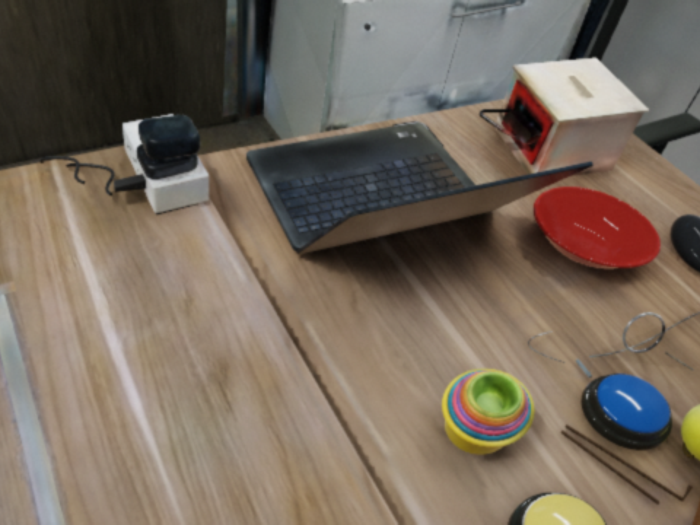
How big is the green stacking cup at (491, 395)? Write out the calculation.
Real span: about 5.7 cm
Edge pixels: (466, 395), (521, 395)
Span in the image = 521 - 466 = 55 px
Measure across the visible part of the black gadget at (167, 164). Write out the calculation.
Real span: about 6.6 cm
Edge pixels: (138, 160), (193, 169)
Span in the image = sqrt((193 - 138)^2 + (169 - 160)^2) = 56 px
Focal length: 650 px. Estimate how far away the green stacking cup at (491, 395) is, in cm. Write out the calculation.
Distance from the camera = focal length * real span / span in the image = 650 * 5.7 / 55 = 67.4 cm
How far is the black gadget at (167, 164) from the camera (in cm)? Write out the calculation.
Distance from the camera = focal length * real span / span in the image = 650 * 6.6 / 56 = 76.6 cm
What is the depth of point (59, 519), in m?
0.546
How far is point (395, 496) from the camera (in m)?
0.637
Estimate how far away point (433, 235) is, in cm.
90.0
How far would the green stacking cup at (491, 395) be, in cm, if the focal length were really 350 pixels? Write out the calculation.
Distance from the camera = focal length * real span / span in the image = 350 * 5.7 / 55 = 36.3 cm
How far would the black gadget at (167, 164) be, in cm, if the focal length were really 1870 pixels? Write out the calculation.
Distance from the camera = focal length * real span / span in the image = 1870 * 6.6 / 56 = 220.4 cm
